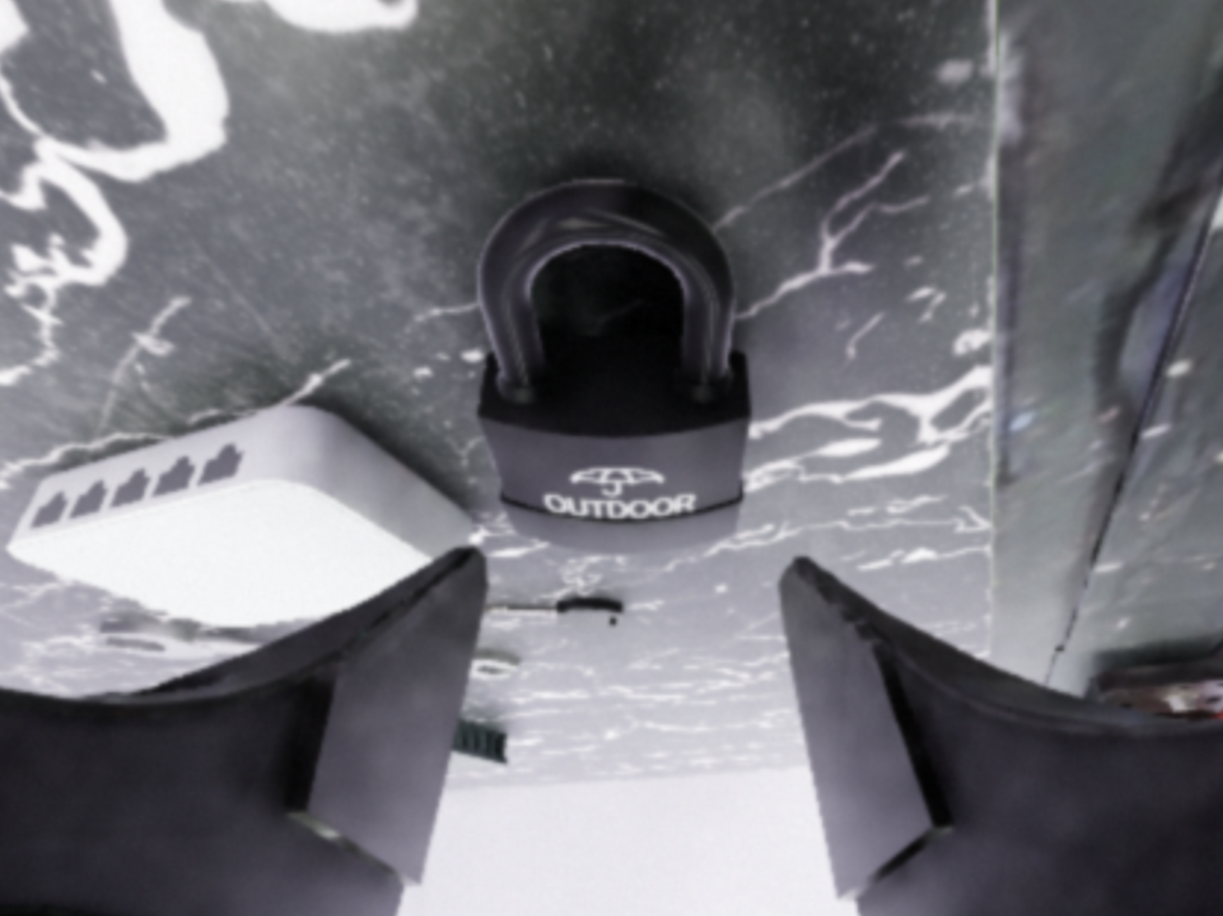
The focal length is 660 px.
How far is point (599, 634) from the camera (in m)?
0.308
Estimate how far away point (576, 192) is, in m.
0.092
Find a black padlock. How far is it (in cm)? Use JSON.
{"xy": [664, 434], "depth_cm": 12.3}
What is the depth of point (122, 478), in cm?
16.6
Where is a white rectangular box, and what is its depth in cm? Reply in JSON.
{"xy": [240, 513], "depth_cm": 15.6}
